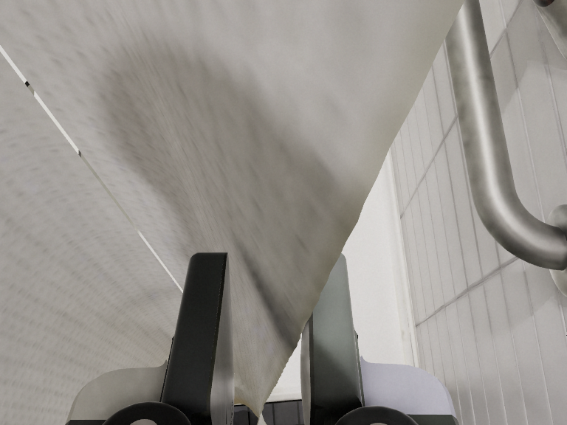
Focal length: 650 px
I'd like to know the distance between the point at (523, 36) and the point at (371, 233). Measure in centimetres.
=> roughly 84.9 centimetres
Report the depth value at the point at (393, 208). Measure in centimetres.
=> roughly 145.2 centimetres
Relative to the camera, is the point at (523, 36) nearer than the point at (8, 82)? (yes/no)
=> no
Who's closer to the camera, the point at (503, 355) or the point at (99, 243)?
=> the point at (99, 243)
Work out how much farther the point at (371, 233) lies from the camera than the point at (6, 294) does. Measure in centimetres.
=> roughly 121.3 centimetres
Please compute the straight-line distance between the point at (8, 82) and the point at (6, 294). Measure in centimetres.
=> roughly 11.7 centimetres
